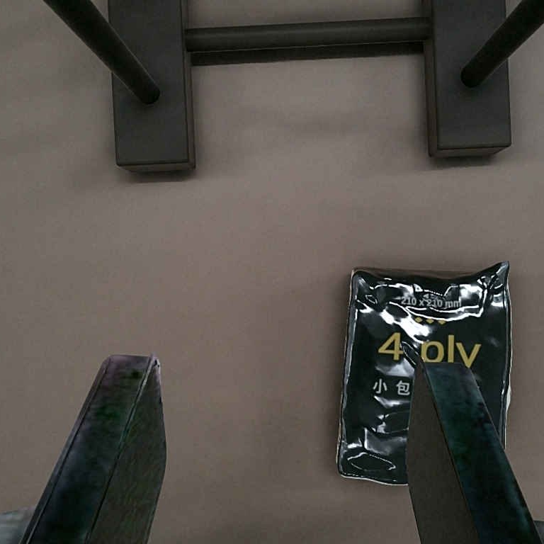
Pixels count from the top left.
The forward offset of the black cup rack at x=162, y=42 from the gripper's fingertips along the gripper's axis is 14.4 cm.
Lining the jaws up with the black cup rack requires a translation of 4.4 cm left and 4.1 cm up.
The gripper is lined up with the spot at x=266, y=30 once it moves 0.9 cm left and 4.5 cm up.
To line the gripper up with the spot at x=457, y=171, it needs to move 6.0 cm right.
The gap from the gripper tips to the spot at x=222, y=413 is around 13.8 cm.
In the pointing direction, the distance still to close between the jaws and the spot at x=266, y=30 is 15.1 cm.
